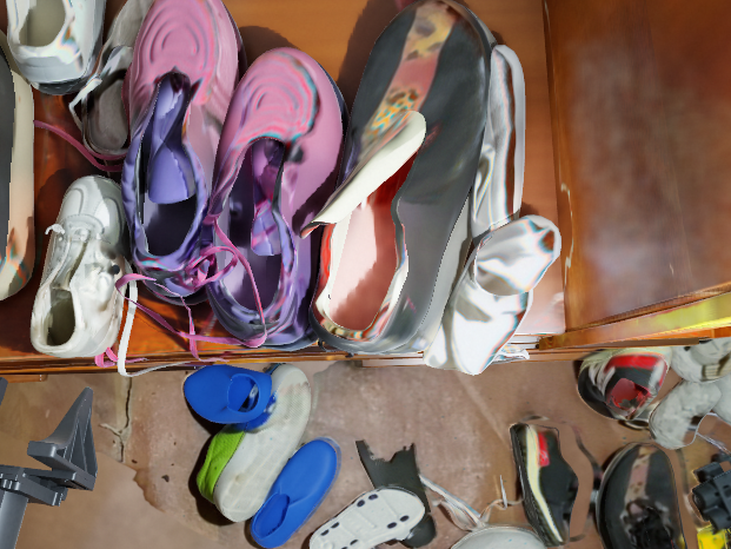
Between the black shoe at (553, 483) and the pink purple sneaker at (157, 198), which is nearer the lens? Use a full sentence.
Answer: In the comparison between the pink purple sneaker at (157, 198) and the black shoe at (553, 483), the closer to the camera is the pink purple sneaker.
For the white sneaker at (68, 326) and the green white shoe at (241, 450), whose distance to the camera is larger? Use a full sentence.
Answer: Comparing the green white shoe at (241, 450) and the white sneaker at (68, 326), the more distant object is the green white shoe.
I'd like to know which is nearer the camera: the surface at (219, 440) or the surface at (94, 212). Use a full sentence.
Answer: When the surface at (219, 440) and the surface at (94, 212) are compared by distance to the camera, the closer is the surface at (94, 212).
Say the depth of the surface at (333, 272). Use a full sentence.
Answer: The surface at (333, 272) is at a depth of 75.5 cm.
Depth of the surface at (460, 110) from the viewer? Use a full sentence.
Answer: The surface at (460, 110) appears at a camera distance of 75.2 cm.
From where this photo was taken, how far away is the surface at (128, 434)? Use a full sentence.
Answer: The surface at (128, 434) sits 144.4 cm from the camera.
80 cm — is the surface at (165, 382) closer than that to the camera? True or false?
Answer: false
